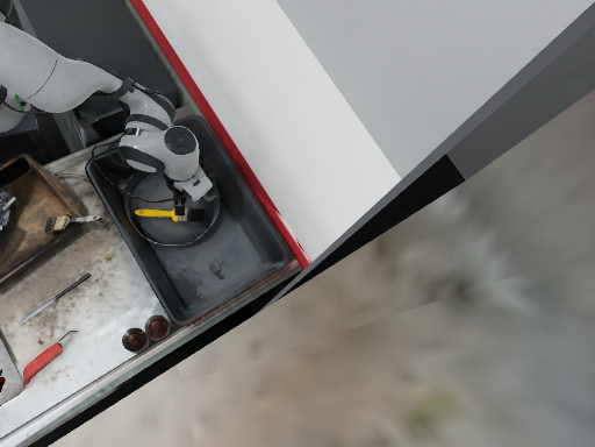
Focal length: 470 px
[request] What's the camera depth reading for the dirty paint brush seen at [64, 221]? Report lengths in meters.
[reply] Around 1.37 meters.
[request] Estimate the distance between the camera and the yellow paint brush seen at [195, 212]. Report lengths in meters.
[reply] Looks like 1.50 meters.
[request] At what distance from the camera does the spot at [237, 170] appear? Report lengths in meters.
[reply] That's 1.46 meters.
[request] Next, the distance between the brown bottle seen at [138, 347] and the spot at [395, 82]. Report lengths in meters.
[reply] 0.95 meters or so.
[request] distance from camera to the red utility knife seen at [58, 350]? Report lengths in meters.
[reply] That's 1.29 meters.
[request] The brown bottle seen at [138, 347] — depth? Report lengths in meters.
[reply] Around 1.24 meters.
